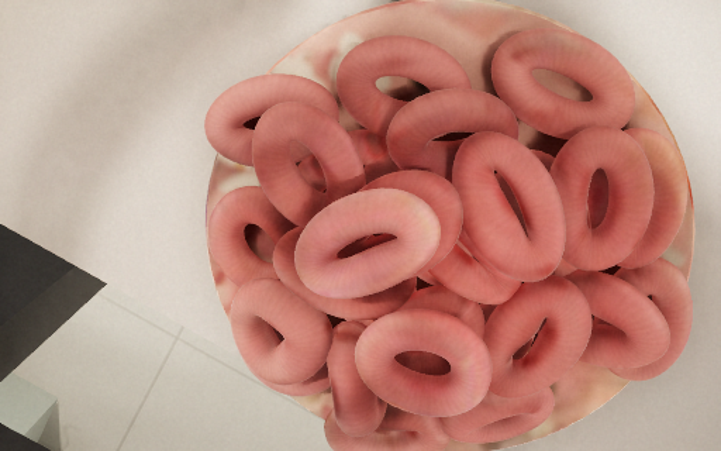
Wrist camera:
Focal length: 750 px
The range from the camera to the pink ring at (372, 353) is 14.1 centimeters.
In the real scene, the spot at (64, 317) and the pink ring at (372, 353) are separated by 22.0 centimeters, point to point.
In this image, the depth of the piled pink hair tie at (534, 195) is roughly 13.0 centimeters.
